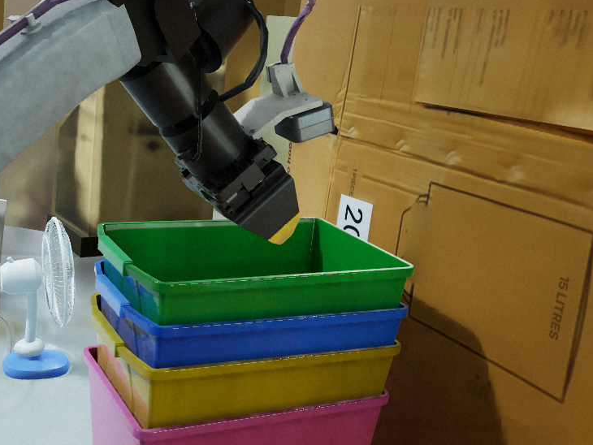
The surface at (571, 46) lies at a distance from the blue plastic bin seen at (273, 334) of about 16.6in.
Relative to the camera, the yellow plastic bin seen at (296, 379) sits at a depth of 34.5in.
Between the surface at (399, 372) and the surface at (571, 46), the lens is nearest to the surface at (571, 46).
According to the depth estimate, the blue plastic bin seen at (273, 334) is 33.1in from the camera.
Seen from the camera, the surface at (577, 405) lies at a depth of 32.1in.
